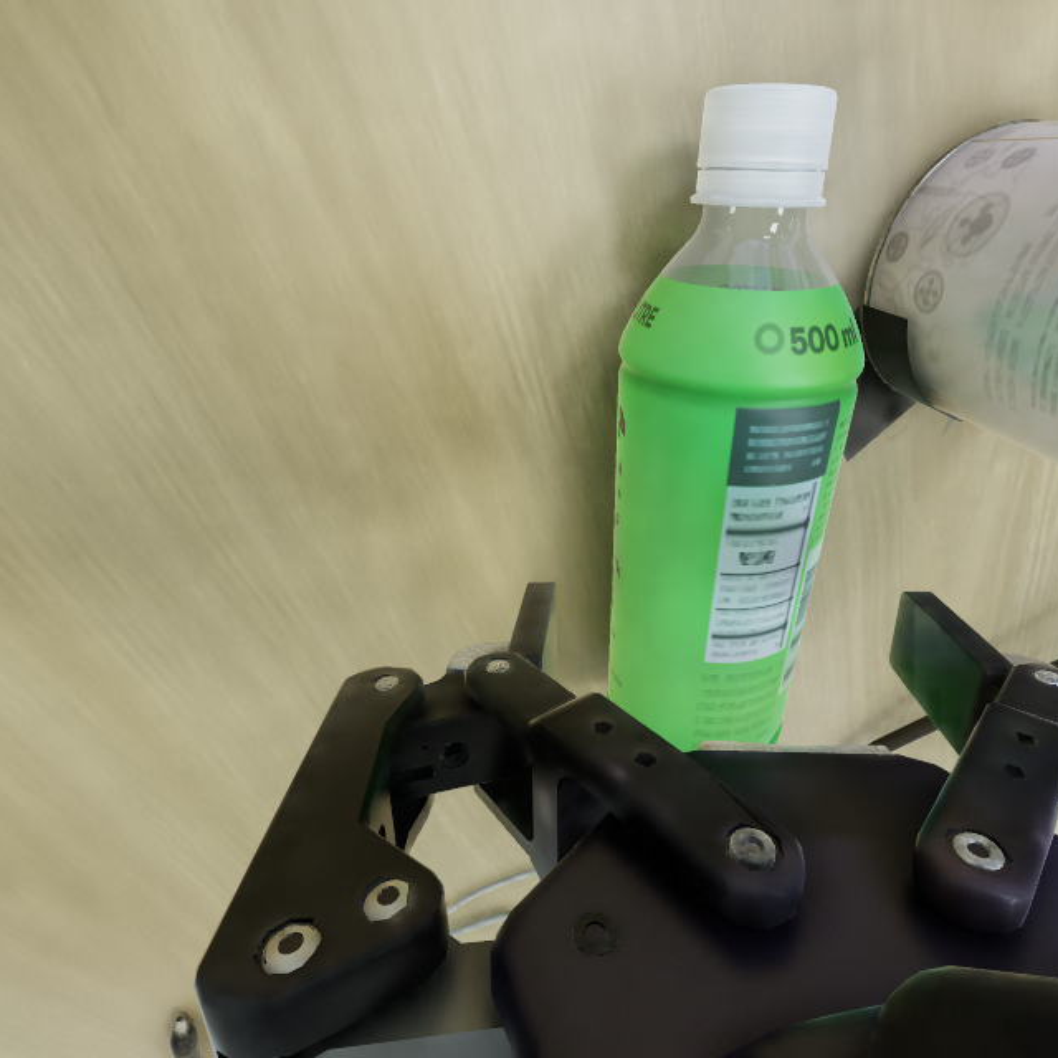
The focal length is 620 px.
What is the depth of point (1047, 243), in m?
0.15
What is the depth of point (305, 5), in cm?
14.2
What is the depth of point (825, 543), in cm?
26.2
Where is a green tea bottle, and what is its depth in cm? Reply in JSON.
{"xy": [757, 476], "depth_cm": 15.6}
